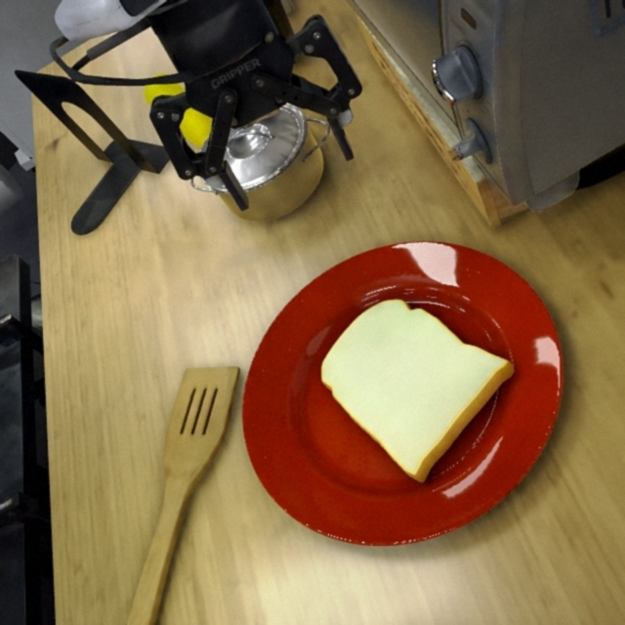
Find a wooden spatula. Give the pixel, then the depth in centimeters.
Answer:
(185, 436), 63.5 centimeters

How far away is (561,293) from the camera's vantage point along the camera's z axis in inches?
22.39

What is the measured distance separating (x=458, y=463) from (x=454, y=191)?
26.1 centimetres

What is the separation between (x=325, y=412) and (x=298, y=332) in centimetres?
7.8

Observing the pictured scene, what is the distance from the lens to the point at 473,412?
20.77 inches

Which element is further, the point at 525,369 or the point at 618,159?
the point at 618,159

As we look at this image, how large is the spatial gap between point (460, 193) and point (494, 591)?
34.4 cm

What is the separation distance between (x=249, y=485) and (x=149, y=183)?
0.420m

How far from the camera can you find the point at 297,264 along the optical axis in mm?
697

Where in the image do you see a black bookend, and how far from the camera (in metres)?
(42, 86), 0.798 metres

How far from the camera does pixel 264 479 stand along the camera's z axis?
561 mm

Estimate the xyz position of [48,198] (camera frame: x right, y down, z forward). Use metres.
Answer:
(-0.337, -0.145, 0.927)

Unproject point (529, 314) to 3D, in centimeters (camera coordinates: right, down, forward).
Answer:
(16.3, 0.2, 54.6)

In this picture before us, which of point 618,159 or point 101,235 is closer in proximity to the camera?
point 618,159

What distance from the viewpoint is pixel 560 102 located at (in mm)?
475

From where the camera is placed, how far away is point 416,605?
0.492 m

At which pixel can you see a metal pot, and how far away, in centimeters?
(283, 185), 70.2 centimeters

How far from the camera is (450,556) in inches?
19.69

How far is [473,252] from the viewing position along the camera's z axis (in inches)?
23.29

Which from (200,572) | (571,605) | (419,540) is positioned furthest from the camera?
(200,572)
